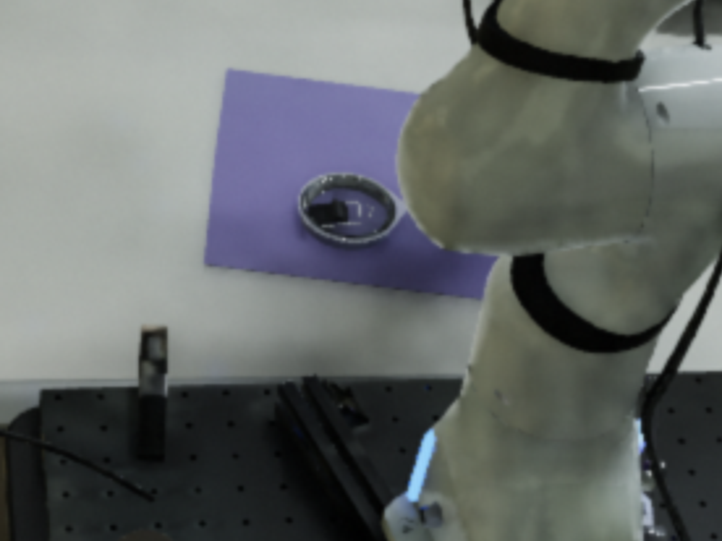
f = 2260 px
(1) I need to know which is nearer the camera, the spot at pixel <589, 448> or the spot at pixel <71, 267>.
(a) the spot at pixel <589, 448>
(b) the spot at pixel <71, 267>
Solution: a
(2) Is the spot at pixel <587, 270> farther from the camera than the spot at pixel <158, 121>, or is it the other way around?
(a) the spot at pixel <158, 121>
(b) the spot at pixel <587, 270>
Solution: a
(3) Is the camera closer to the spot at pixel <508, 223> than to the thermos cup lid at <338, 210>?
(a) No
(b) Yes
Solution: b
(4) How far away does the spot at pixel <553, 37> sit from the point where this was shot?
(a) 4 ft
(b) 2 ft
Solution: a
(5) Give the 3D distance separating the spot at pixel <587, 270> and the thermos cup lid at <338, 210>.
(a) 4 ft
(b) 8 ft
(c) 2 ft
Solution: c
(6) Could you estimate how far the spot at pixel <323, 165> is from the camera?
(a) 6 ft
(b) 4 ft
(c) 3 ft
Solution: a
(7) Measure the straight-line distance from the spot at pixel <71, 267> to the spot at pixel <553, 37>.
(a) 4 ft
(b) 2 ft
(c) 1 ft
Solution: b
